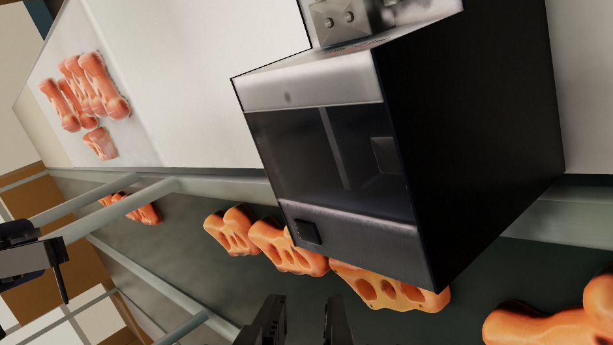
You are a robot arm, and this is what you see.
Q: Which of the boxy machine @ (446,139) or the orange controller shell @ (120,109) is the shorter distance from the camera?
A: boxy machine
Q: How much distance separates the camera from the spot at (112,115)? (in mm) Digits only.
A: 951
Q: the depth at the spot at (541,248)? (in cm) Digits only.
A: 32.8
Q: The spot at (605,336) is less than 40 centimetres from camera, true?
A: yes
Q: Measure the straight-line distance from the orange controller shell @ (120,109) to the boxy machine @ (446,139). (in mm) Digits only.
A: 873
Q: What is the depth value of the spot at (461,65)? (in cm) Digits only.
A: 21.1
